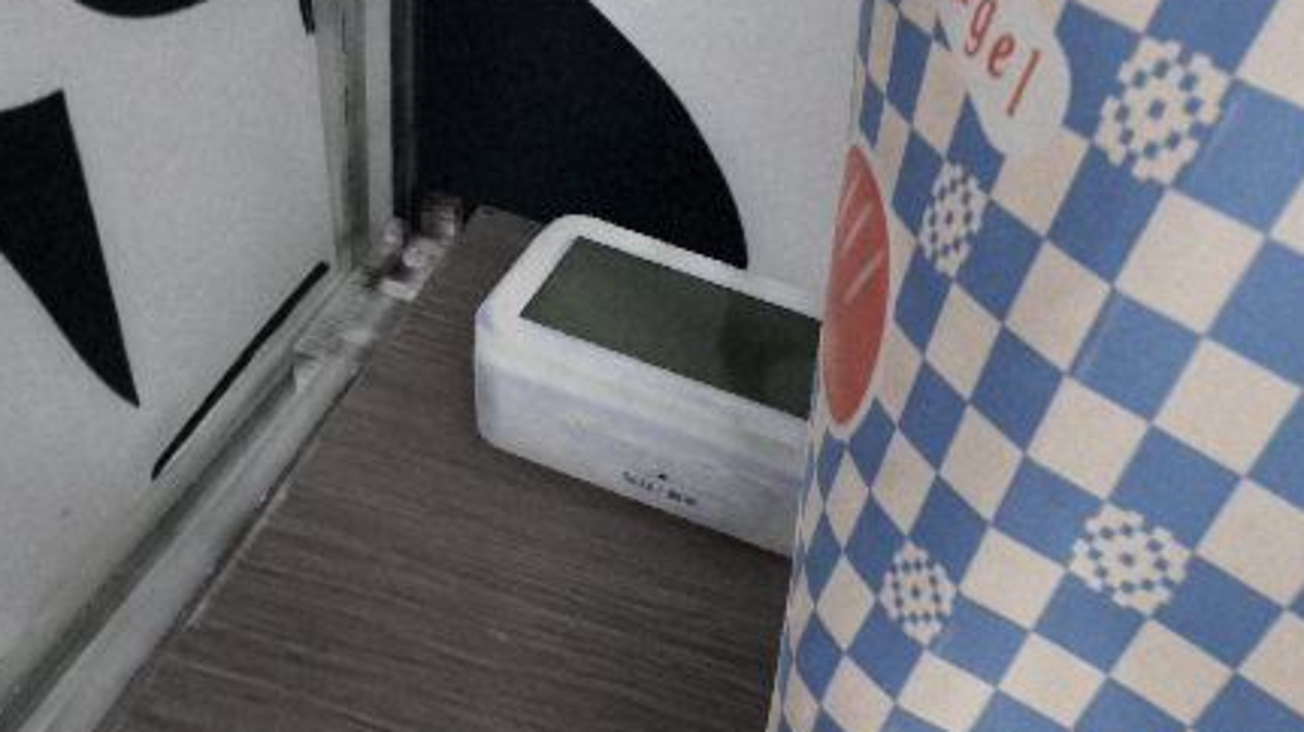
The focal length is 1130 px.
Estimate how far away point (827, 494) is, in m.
0.185
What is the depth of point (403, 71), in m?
0.442
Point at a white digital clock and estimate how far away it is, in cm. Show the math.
Pixel: (703, 349)
Endpoints: (614, 492), (698, 254)
Span in pixels = sqrt((698 - 614)**2 + (492 - 254)**2) = 252 px
True span ~ 8.3 cm
Depth = focal length * true span / span in pixels = 1130 * 8.3 / 252 = 37.2 cm
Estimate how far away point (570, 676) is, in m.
0.307
